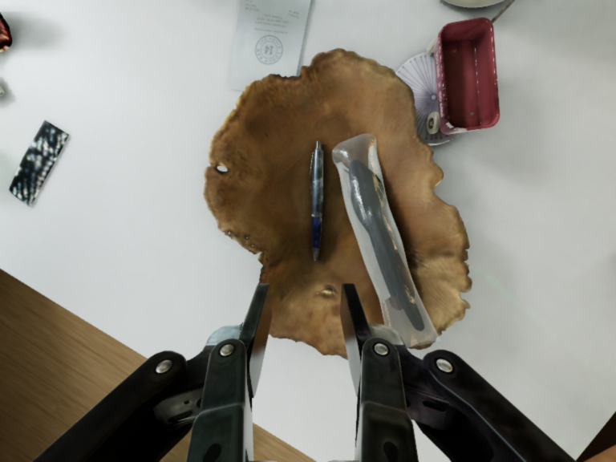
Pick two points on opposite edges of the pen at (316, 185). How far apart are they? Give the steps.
Real size: about 13.6 cm
Edge pixels: (316, 142), (316, 261)
Apparent size = 261 - 142 = 119 px
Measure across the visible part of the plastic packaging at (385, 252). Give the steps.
Real size: about 22.0 cm
Edge pixels: (349, 138), (416, 346)
Apparent size = sqrt((416 - 349)^2 + (346 - 138)^2) = 219 px
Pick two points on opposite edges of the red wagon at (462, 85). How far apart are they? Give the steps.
Real size: about 10.4 cm
Edge pixels: (456, 133), (471, 19)
Apparent size = sqrt((471 - 456)^2 + (133 - 19)^2) = 115 px
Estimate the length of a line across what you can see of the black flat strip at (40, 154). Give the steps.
Real size: about 11.0 cm
Edge pixels: (17, 198), (56, 126)
Apparent size = sqrt((56 - 17)^2 + (198 - 126)^2) = 82 px
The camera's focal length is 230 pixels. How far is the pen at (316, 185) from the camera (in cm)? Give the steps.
Depth = focal length * real size / apparent size = 230 * 13.6 / 119 = 26.3 cm
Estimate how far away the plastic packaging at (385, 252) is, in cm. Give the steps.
Depth = focal length * real size / apparent size = 230 * 22.0 / 219 = 23.1 cm
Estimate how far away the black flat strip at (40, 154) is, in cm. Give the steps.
Depth = focal length * real size / apparent size = 230 * 11.0 / 82 = 30.9 cm
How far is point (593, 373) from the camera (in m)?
0.277
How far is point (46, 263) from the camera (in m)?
0.308
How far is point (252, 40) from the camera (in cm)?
27.3
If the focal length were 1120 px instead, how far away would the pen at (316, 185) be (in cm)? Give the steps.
Depth = focal length * real size / apparent size = 1120 * 13.6 / 119 = 128.0 cm
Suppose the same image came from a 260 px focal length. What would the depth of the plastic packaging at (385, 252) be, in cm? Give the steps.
Depth = focal length * real size / apparent size = 260 * 22.0 / 219 = 26.1 cm
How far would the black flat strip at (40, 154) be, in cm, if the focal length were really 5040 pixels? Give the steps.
Depth = focal length * real size / apparent size = 5040 * 11.0 / 82 = 676.1 cm
